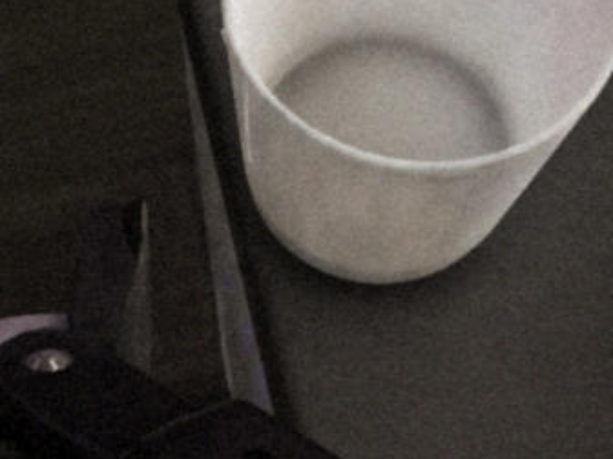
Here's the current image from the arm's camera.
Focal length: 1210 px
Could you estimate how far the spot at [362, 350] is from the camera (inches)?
around 11.3 inches
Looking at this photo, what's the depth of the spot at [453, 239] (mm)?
around 261 millimeters
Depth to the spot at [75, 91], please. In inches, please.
around 36.8 inches
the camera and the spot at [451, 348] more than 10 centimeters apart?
yes
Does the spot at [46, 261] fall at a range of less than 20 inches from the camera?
no
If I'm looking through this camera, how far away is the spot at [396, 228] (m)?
around 0.245 meters
